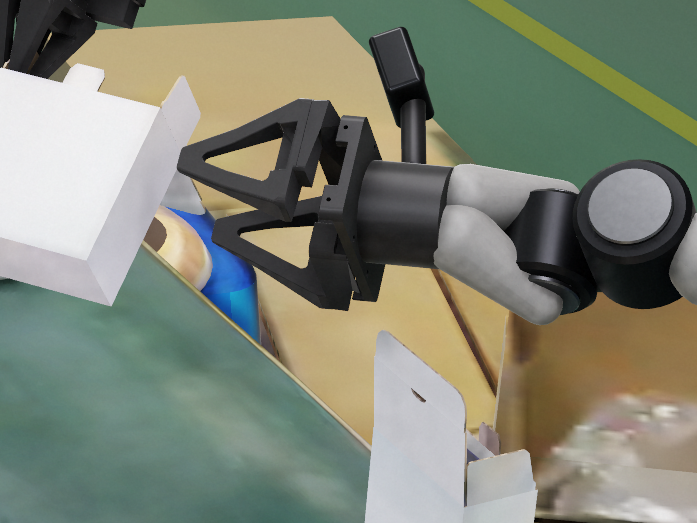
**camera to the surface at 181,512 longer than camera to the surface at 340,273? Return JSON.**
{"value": true}

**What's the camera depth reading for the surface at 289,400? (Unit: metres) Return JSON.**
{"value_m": 1.91}

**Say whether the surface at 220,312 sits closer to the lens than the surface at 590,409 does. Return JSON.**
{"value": true}

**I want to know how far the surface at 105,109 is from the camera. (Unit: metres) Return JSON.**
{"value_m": 1.53}

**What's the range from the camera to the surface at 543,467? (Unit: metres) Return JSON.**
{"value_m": 2.41}

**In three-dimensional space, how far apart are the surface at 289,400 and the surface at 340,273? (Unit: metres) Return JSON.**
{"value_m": 0.43}

